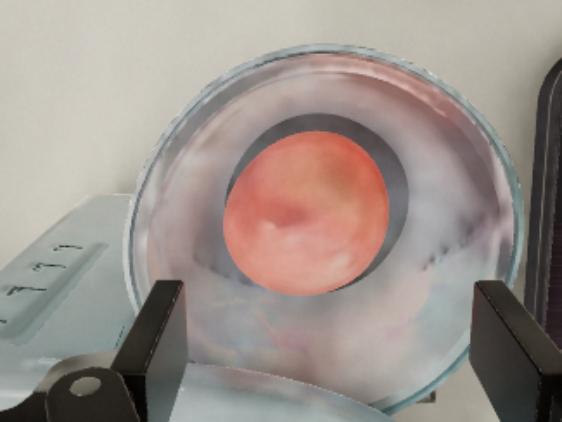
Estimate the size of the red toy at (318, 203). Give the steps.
Real span ≈ 5.4 cm
Edge pixels: (247, 275), (368, 154)
Apparent span = √((368 − 247)² + (275 − 154)²) = 171 px
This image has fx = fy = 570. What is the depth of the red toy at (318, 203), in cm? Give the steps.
Distance from the camera = focal length × real span / apparent span = 570 × 5.4 / 171 = 18.0 cm
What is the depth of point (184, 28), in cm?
33.9
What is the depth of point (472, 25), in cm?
33.6
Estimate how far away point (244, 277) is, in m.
0.210
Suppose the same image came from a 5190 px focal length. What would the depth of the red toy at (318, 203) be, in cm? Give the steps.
Distance from the camera = focal length × real span / apparent span = 5190 × 5.4 / 171 = 163.9 cm
